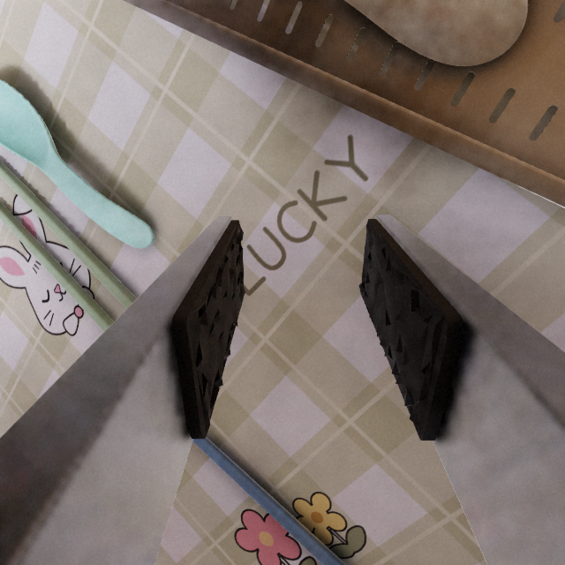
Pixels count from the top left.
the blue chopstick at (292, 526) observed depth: 0.19 meters
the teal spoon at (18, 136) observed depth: 0.22 meters
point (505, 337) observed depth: 0.04 meters
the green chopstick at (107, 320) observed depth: 0.22 meters
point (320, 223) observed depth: 0.17 meters
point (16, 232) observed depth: 0.23 meters
